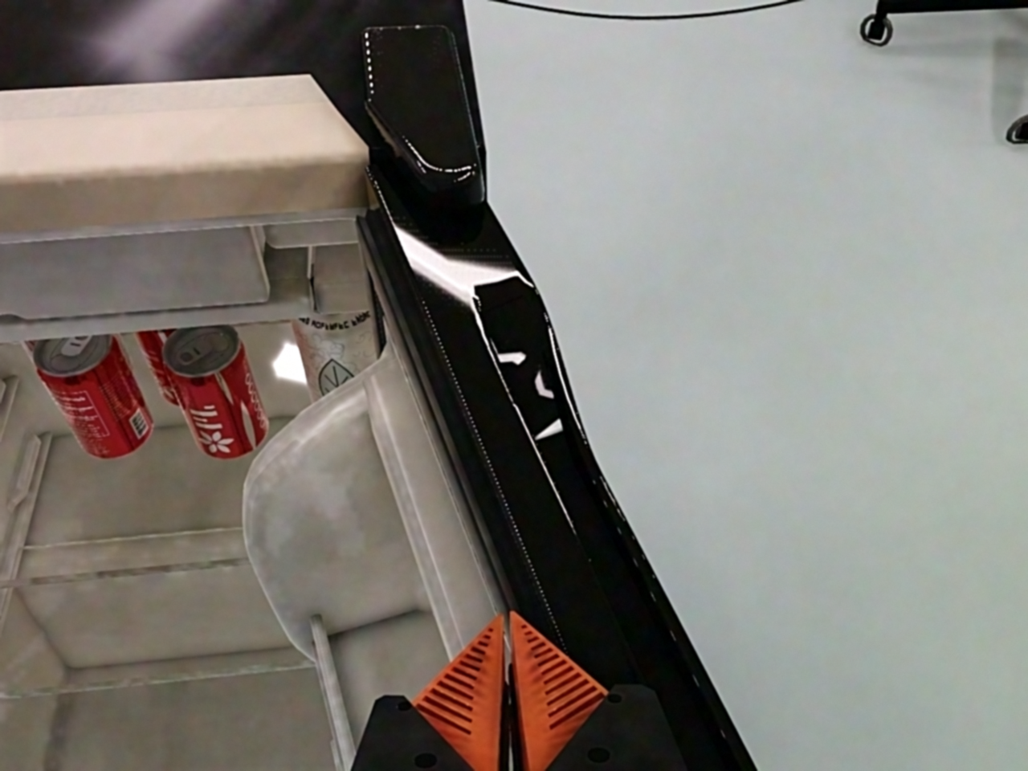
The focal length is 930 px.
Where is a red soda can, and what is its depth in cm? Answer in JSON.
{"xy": [201, 384], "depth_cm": 63.4}
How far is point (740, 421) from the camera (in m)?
1.260
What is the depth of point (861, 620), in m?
1.074
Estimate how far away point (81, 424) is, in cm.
66.7
